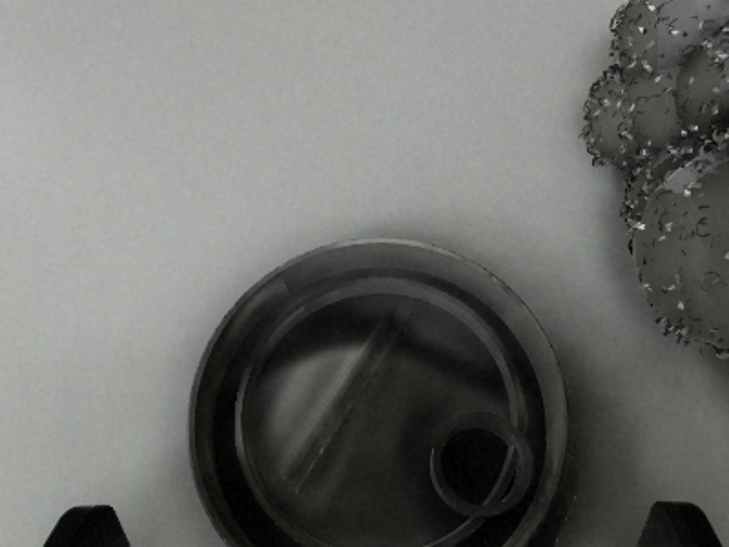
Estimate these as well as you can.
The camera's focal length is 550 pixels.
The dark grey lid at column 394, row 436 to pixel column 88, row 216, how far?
4.3 in
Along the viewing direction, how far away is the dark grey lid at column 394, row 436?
4.8 in
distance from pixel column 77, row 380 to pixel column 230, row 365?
1.6 in
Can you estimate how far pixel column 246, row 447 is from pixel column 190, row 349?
1.4 in
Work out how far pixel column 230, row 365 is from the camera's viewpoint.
5.3 in
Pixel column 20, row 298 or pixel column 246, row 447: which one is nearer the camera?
Pixel column 246, row 447
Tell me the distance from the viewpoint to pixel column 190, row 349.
5.6 in
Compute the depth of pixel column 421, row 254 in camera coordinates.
5.4 in
